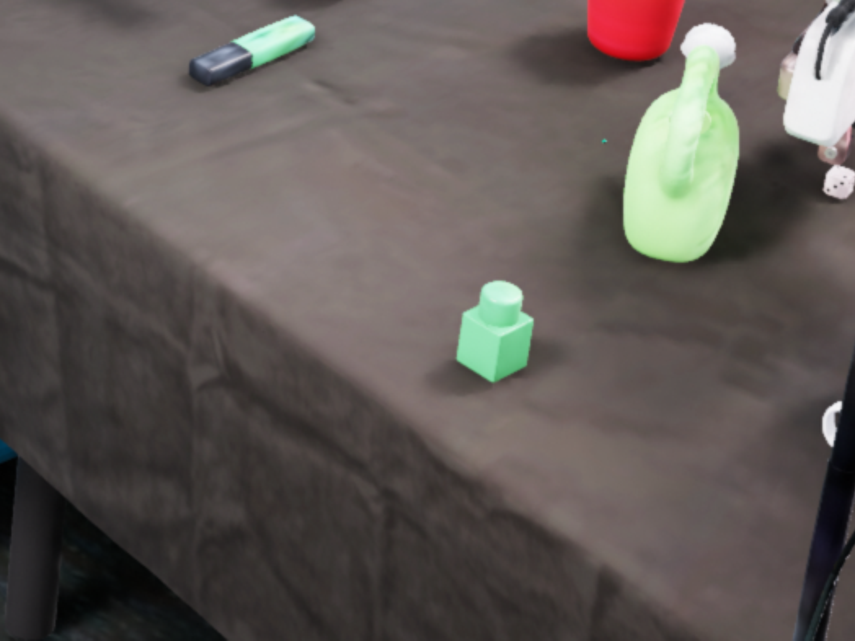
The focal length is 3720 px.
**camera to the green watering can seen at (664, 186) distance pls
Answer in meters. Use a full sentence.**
The green watering can seen at (664, 186) appears at a camera distance of 2.4m.

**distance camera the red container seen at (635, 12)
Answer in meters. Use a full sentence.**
The z-distance from the camera to the red container seen at (635, 12) is 2.6m.

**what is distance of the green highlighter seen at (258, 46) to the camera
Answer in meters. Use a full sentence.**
Relative to the camera, the green highlighter seen at (258, 46) sits at a depth of 2.6m.

